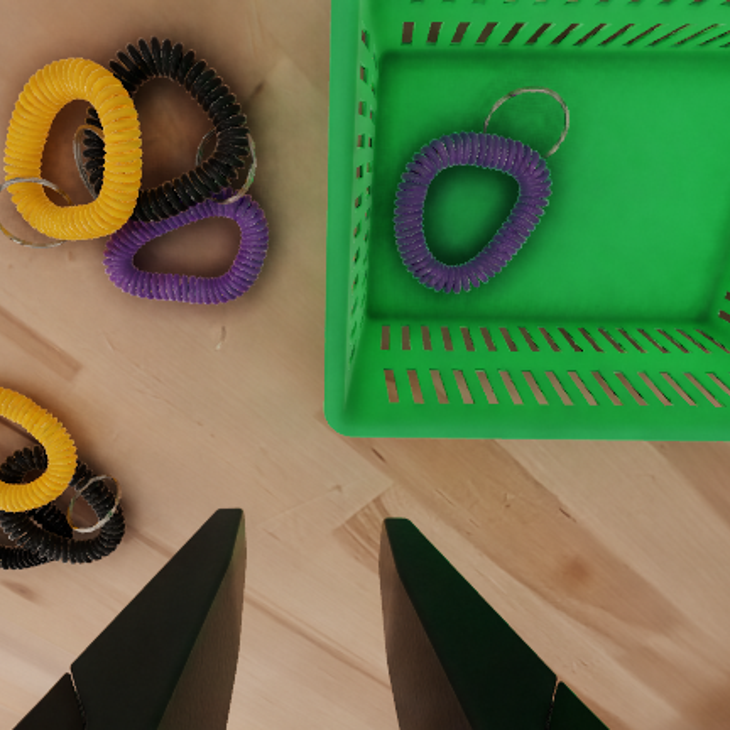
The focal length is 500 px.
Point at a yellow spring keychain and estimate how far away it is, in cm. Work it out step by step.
Pixel: (117, 203)
Endpoints: (51, 248), (97, 64)
Apparent size = sqrt((97 - 51)**2 + (248 - 64)**2) = 190 px
Physical size ~ 6.1 cm
Depth = focal length * physical size / apparent size = 500 * 6.1 / 190 = 16.1 cm
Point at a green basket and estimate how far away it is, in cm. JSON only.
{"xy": [649, 223], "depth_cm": 17.1}
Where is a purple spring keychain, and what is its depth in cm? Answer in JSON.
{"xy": [519, 166], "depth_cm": 15.5}
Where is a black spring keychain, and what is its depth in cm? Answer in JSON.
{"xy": [107, 506], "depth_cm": 21.7}
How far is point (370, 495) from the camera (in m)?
0.225
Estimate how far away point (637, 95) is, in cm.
15.4
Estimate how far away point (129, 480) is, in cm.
22.3
